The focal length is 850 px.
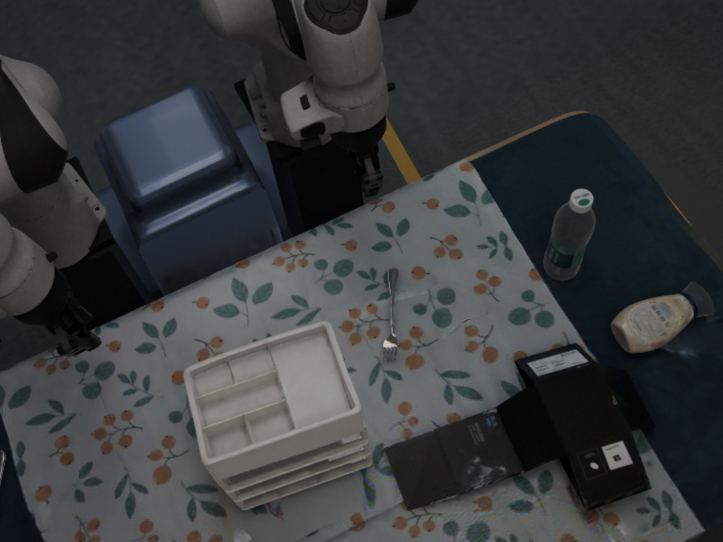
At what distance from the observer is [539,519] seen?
1.261 m

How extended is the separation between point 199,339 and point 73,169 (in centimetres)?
42.9

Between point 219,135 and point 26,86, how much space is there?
1.446 feet

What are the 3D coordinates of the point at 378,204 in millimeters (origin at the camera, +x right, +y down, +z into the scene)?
(31, -118, 1516)

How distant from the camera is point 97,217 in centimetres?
151.6

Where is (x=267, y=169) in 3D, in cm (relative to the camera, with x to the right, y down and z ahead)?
(-23.1, -25.0, 209.4)

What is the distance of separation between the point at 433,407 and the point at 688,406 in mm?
386

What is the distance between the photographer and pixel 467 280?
56.78 inches

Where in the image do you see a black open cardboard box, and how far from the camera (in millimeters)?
[468, 451], 1293 millimeters

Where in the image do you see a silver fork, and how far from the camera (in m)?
[392, 283], 1.441 m

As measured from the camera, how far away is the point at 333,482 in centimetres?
130.3

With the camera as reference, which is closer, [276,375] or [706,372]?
[276,375]

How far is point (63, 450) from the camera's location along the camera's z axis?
52.98 inches

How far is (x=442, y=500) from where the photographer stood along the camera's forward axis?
127.2cm

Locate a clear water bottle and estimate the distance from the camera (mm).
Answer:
(564, 257), 1357 mm

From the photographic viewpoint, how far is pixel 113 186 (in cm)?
164.2

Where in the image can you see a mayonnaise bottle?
(678, 310)

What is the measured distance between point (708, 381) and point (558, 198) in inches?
15.31

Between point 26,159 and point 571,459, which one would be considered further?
point 571,459

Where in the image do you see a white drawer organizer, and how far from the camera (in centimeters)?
[300, 395], 116.7 centimeters

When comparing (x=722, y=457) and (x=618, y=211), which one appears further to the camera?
(x=618, y=211)

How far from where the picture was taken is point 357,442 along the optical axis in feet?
3.923
